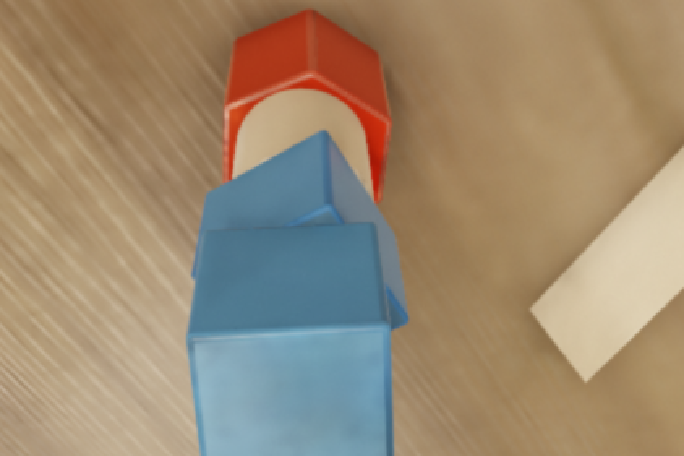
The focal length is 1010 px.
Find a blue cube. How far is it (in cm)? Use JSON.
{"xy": [295, 354], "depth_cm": 14.5}
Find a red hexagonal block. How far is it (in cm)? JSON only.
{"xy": [281, 51], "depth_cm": 23.5}
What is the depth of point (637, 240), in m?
0.277
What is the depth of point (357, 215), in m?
0.180
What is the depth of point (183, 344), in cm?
30.4
